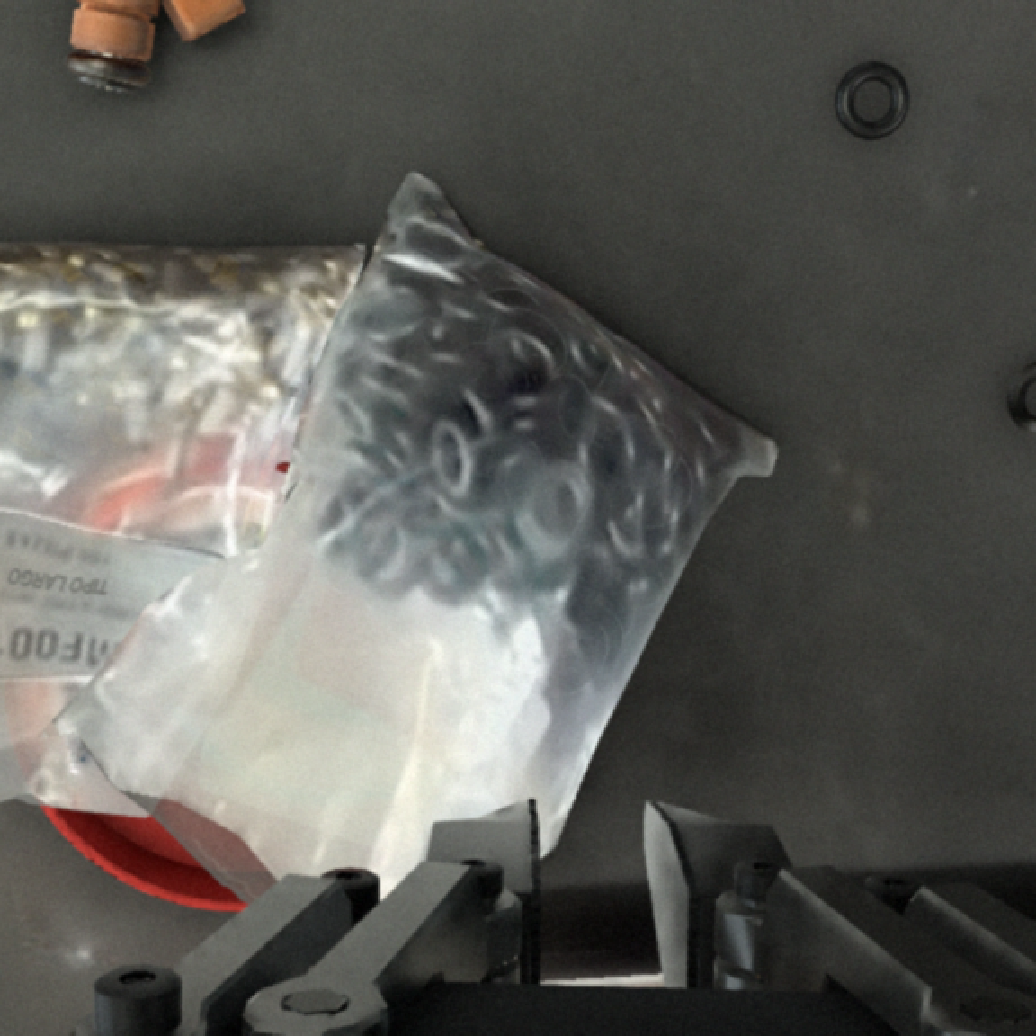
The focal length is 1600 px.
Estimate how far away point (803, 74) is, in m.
0.301
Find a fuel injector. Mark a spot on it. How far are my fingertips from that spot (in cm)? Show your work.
Where the fingertips would meet: pixel (589, 820), depth ≈ 23.4 cm
Fuel injector: pixel (103, 49), depth ≈ 26.7 cm
Ahead = object depth − fingertip depth = 26.7 − 23.4 = 3.3 cm
Right of the fingertips ≈ -7.9 cm
Down from the fingertips ≈ -12.3 cm
Distance = √(ahead² + right² + down²) = √(3.3² + (-7.9)² + (-12.3)²) = 15.0 cm
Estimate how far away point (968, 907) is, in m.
0.145
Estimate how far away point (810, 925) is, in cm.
14.8
